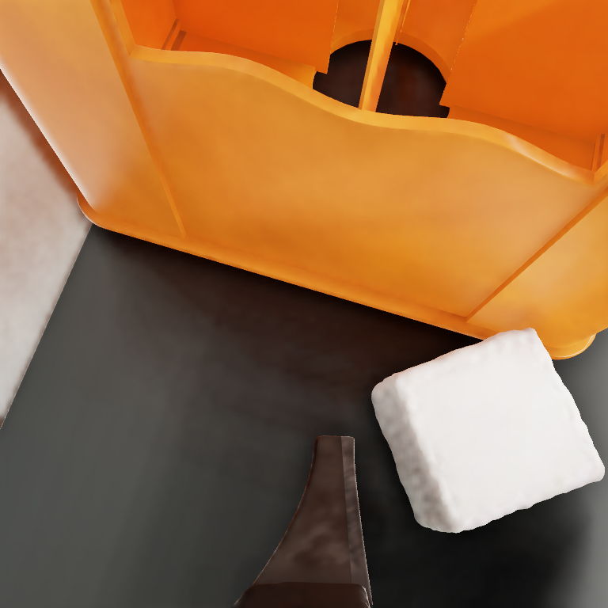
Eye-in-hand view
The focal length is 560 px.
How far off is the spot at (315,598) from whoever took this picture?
6.3 centimeters
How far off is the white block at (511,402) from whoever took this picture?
11.0 centimeters
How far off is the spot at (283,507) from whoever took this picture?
12.7 centimeters
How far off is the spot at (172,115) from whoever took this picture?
9.0 centimeters
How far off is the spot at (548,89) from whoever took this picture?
14.4 centimeters
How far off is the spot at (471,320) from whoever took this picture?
13.1 centimeters
